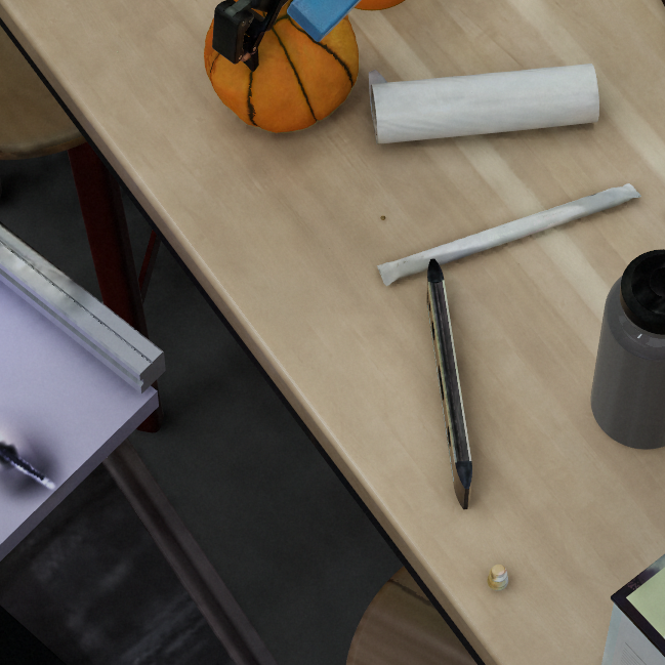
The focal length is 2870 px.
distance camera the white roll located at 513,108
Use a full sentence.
The camera's distance to the white roll located at 513,108 comes out to 2.59 meters.

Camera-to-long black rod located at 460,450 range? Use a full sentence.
In this image, the depth of the long black rod located at 460,450 is roughly 2.43 meters.

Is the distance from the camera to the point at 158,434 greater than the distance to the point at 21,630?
yes

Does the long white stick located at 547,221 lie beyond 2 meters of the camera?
yes

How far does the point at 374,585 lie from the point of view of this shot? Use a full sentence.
Measured from the camera, the point at 374,585 is 3.47 meters away.

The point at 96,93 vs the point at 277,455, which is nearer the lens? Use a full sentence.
Between the point at 96,93 and the point at 277,455, the one more in the foreground is the point at 96,93.

